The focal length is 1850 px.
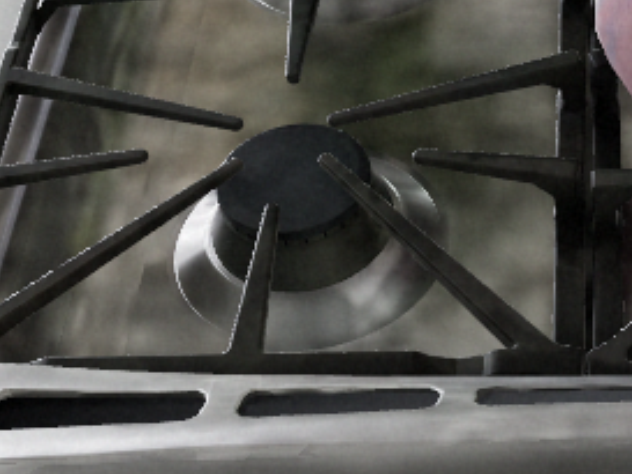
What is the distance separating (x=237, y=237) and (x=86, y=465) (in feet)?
0.62

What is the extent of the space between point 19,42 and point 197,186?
0.15 metres

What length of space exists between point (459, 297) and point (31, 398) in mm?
175

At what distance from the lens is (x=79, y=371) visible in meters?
0.73

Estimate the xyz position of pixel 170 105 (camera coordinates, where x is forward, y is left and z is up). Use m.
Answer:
(0.850, 0.067, 0.061)

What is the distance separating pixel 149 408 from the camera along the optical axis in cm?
70.9

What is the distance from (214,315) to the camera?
2.794 feet

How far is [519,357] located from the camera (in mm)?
713

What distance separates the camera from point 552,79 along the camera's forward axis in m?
0.83

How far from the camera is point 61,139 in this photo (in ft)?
2.98

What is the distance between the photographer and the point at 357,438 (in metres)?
0.66

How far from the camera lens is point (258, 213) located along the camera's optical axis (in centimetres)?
83.3

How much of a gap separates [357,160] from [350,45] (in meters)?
0.14

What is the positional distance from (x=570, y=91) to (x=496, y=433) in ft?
0.78

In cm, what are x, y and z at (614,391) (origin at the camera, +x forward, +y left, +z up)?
(68.0, -10.8, -5.6)

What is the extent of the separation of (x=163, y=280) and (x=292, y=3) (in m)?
0.15

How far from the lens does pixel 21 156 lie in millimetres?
897

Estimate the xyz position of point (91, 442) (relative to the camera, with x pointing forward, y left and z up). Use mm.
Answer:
(684, 83, -77)
